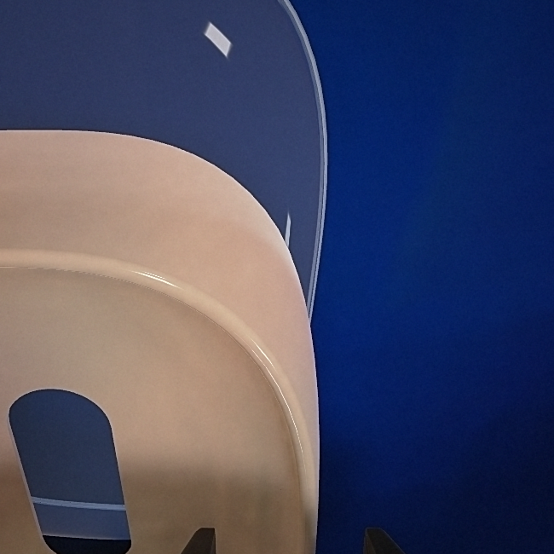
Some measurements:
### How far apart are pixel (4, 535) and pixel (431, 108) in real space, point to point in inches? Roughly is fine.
5

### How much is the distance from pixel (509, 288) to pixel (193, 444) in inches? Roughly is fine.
3

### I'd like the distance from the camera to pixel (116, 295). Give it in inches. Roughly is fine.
4

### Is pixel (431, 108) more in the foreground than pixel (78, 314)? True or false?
false

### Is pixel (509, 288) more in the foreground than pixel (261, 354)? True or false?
false

